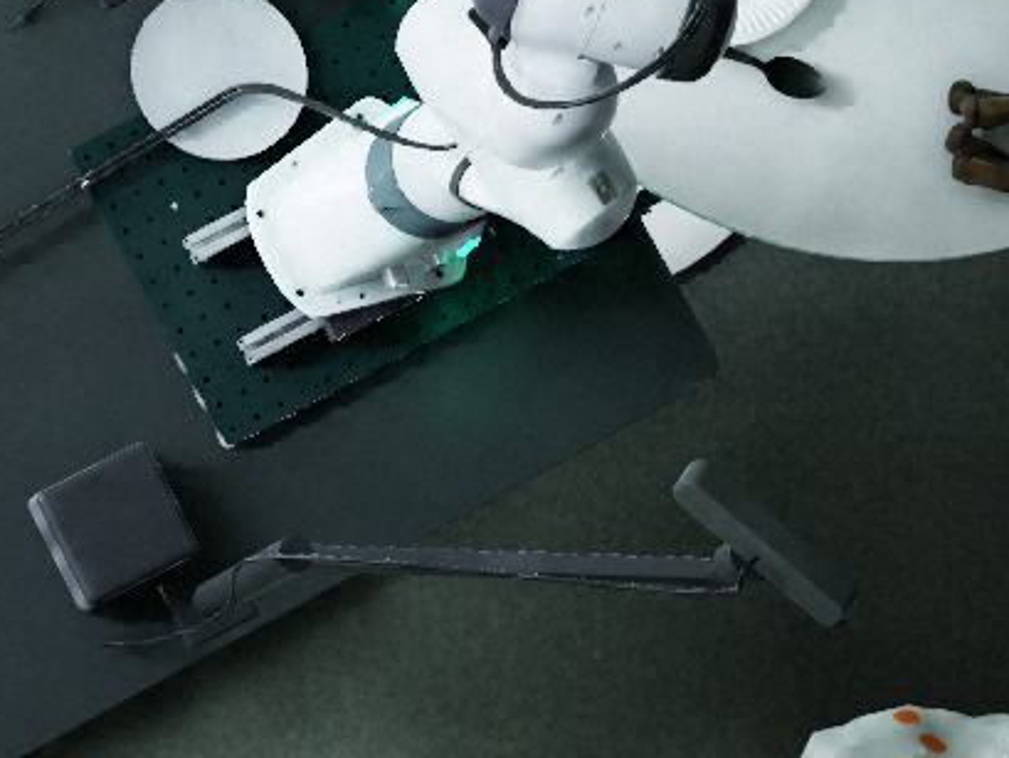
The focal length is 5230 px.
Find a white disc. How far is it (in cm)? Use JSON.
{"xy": [188, 70], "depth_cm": 478.4}
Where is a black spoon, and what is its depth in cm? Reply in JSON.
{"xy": [798, 77], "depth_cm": 480.9}
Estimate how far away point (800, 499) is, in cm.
586.9
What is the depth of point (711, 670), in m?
5.800
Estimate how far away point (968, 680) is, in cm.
587.5
